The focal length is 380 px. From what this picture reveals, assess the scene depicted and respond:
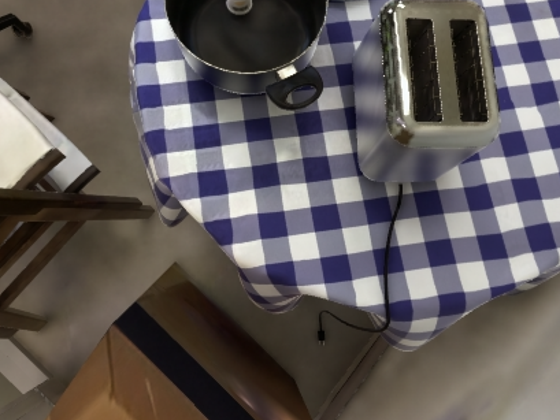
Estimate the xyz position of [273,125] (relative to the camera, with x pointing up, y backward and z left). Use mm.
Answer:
(144, -632, 11)

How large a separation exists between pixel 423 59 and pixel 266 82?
0.752 ft

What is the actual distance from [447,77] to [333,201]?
0.256 meters

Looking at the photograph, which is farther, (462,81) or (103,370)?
(103,370)

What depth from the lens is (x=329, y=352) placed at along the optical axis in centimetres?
133.3

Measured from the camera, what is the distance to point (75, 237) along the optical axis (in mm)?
1325

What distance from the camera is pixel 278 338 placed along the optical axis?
1329mm

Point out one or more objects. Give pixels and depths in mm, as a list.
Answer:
- silver toaster [404, 118]: 450 mm

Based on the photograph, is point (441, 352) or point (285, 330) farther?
point (285, 330)

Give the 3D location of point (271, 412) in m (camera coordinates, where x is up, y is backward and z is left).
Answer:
(-0.413, -0.844, 0.016)

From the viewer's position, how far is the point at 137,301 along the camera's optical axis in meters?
0.733

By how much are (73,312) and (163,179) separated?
3.020 ft

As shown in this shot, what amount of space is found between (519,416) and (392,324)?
9.99 inches

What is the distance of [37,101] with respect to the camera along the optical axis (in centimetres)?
136.1

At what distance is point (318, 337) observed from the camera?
1326mm

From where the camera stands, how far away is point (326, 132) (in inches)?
25.01

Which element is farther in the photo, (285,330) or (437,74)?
(285,330)

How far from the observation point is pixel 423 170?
21.77 inches
